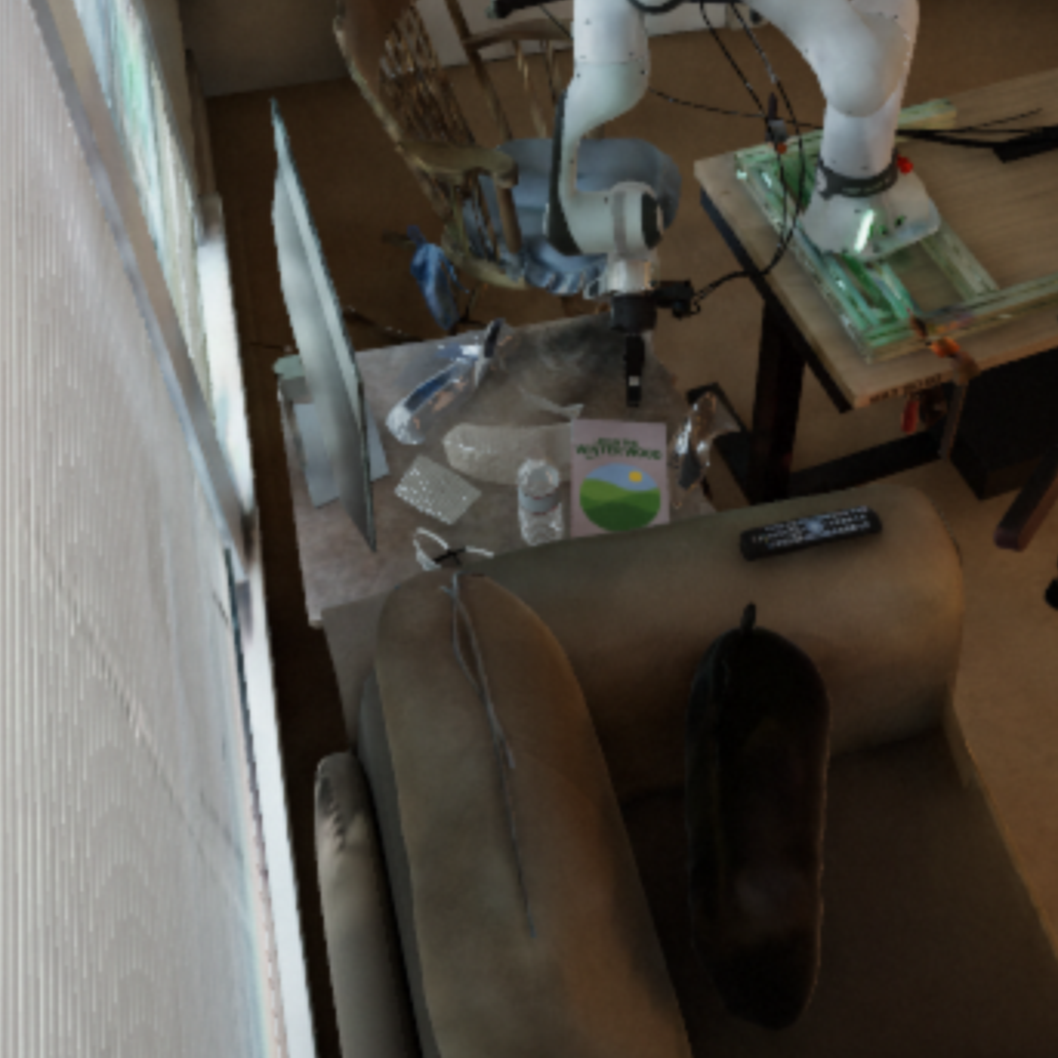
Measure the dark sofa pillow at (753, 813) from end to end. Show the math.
Actual size ≈ 50.2 cm
Edges: (744, 1020), (763, 626)
Size in the image = sqrt((763 - 744)^2 + (1020 - 626)^2) = 394 px
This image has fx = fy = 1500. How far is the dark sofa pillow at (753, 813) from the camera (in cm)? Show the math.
Depth = focal length * actual size / size in the image = 1500 * 50.2 / 394 = 191.1 cm
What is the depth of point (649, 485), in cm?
236.2
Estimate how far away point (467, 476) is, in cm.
238.8
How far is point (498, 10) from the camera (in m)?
2.465
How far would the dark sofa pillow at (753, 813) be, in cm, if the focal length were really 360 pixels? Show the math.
Depth = focal length * actual size / size in the image = 360 * 50.2 / 394 = 45.9 cm
